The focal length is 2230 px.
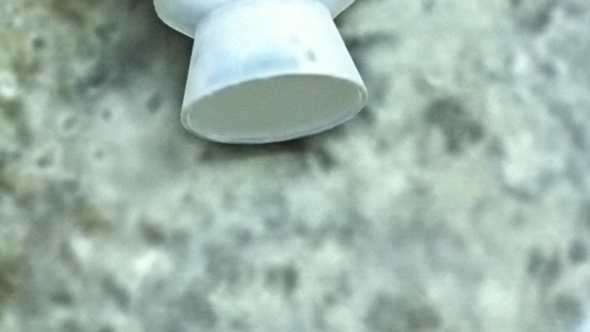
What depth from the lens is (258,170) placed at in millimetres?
391

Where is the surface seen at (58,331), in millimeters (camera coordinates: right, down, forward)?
(-41, 29, 384)

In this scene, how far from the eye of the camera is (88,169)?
390mm

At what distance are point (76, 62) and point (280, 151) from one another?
40 mm

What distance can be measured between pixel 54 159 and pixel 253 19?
51 mm

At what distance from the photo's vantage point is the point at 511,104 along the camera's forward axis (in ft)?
1.29

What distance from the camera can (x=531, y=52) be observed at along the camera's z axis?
1.298 feet

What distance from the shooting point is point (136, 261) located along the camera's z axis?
1.269ft

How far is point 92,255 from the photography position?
38.7cm

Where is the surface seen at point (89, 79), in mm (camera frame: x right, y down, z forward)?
(-36, -15, 394)

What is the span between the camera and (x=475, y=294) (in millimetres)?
386

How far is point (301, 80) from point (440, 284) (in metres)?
0.05

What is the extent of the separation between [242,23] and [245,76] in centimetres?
1.1

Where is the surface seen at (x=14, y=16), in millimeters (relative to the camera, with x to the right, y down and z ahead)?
(-50, -27, 397)

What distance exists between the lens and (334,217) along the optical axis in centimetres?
38.9

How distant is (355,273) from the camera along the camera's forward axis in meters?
0.39
